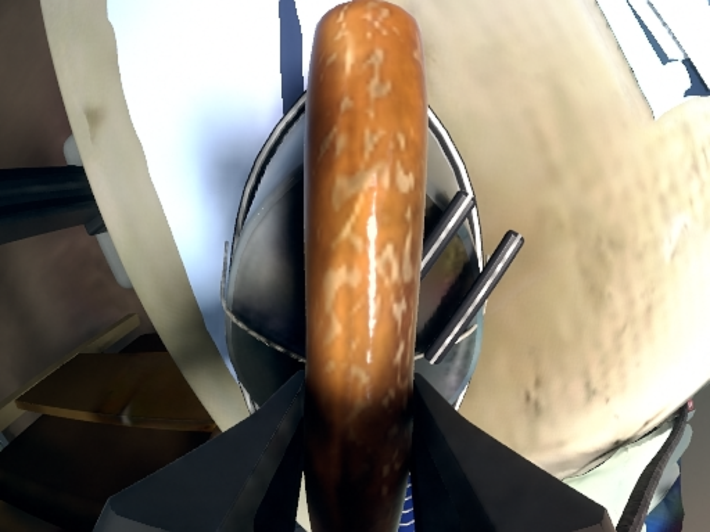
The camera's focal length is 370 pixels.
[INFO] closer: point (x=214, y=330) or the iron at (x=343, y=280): the iron at (x=343, y=280)
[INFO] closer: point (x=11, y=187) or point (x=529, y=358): point (x=529, y=358)
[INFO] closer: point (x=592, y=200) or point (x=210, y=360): point (x=592, y=200)
